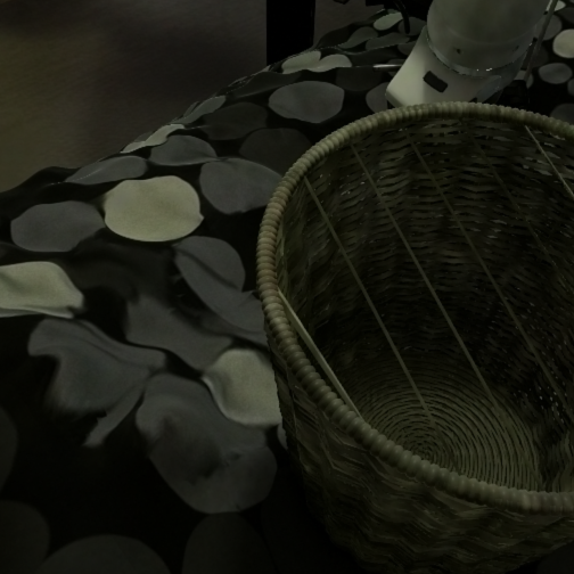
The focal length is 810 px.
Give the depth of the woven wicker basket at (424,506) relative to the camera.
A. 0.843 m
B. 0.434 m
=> B
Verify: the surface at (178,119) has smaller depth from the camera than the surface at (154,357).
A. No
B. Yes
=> A
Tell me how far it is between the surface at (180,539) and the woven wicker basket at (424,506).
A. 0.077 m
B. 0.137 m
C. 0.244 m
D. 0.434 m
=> C
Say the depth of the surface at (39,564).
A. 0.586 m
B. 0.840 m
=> A
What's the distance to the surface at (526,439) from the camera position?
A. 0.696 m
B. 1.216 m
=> A
